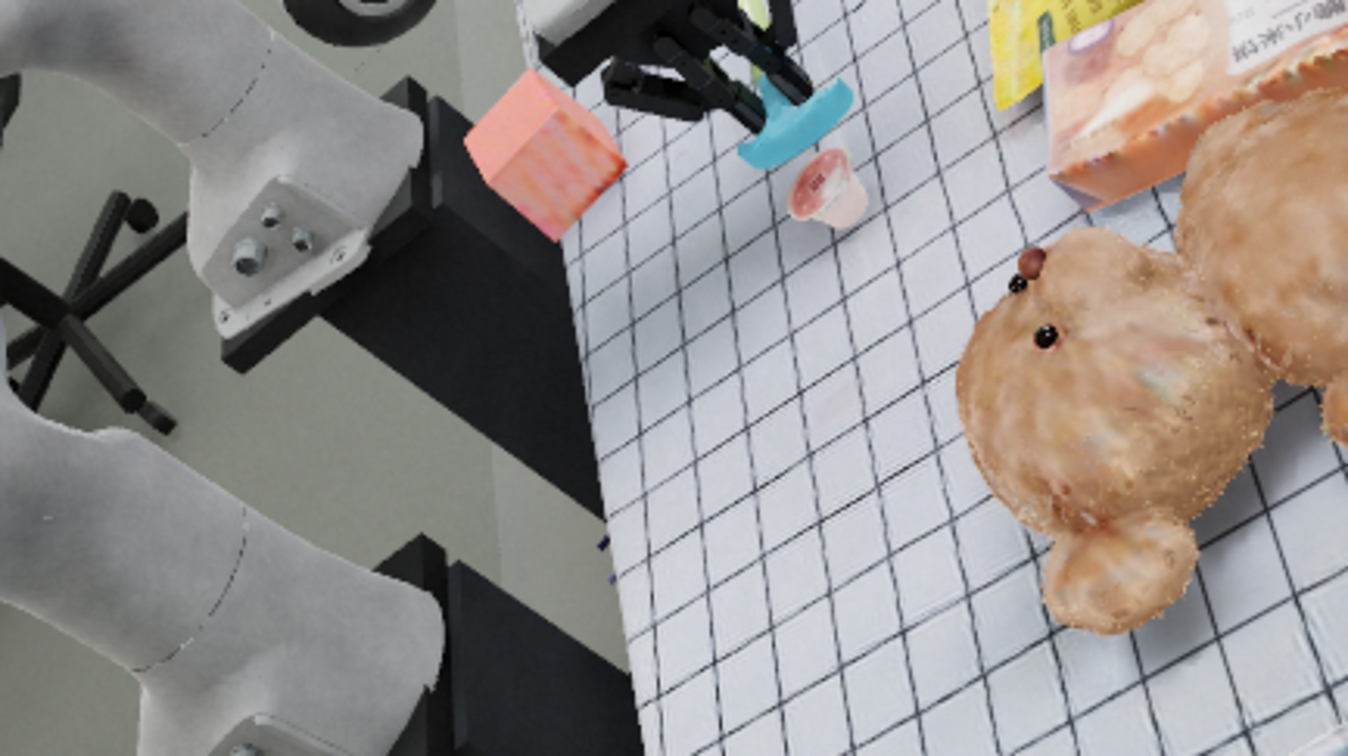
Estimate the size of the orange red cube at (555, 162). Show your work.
Real span ≈ 9.5 cm
Edges: (494, 106), (595, 198)
Span in pixels = √((595 - 494)² + (198 - 106)²) = 137 px
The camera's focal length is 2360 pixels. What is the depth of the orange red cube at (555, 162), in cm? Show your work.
Depth = focal length × real span / span in pixels = 2360 × 9.5 / 137 = 163.6 cm
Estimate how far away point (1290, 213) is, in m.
1.003
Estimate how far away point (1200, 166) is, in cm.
112.4
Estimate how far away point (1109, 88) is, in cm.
119.9
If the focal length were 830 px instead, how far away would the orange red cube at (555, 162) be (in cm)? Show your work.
Depth = focal length × real span / span in pixels = 830 × 9.5 / 137 = 57.6 cm
